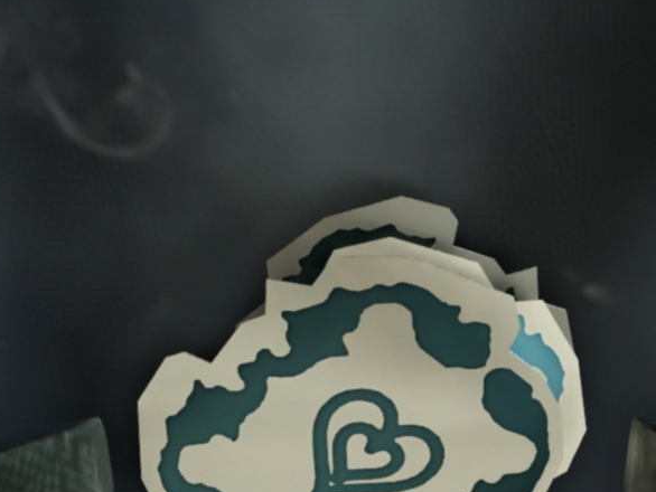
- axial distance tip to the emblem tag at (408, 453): 11 millimetres
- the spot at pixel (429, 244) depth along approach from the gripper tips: 16 millimetres
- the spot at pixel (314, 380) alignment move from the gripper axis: Left: 8 millimetres / up: 7 millimetres
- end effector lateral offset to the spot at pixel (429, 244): Right: 10 millimetres
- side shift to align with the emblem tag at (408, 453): Right: 7 millimetres
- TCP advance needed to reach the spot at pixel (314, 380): 11 millimetres
